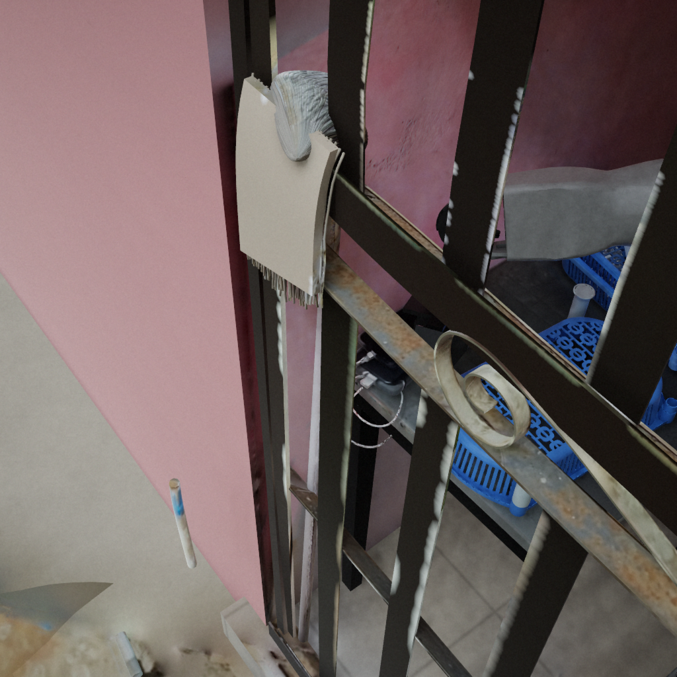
Report the depth difference of the point at (x=53, y=414) with respect to the point at (x=481, y=268).
Options: 320 centimetres | 72 centimetres | 152 centimetres
152 centimetres
Please tell me the depth of the point at (x=305, y=180) as seen from the camera.
Options: 155 centimetres | 75 centimetres
75 centimetres
What's the depth of the point at (x=366, y=401) in this frame?
Options: 60 centimetres | 129 centimetres
129 centimetres
Does the point at (x=368, y=252) fall at a range of less than 60 centimetres from the camera?
Options: No | Yes
No
Tell me the distance from the viewpoint to the point at (x=28, y=518).
Options: 509 centimetres | 124 centimetres | 317 centimetres | 198 centimetres
198 centimetres
How much distance lies between the point at (x=368, y=252) and the point at (x=366, y=401), point to point?
Options: 57 centimetres | 28 centimetres
57 centimetres
